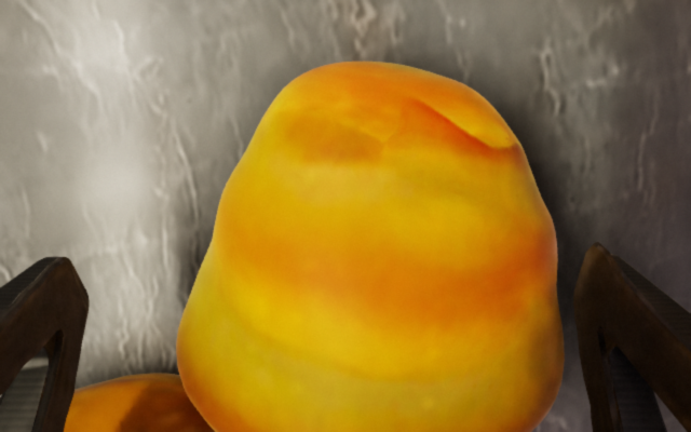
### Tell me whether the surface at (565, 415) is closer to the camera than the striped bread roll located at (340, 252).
no

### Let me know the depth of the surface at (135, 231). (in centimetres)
around 12.8 cm

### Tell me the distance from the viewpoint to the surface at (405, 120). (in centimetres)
around 8.2 cm

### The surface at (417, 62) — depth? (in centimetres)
around 11.6 cm

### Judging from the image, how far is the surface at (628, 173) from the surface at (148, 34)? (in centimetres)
around 10.5 cm

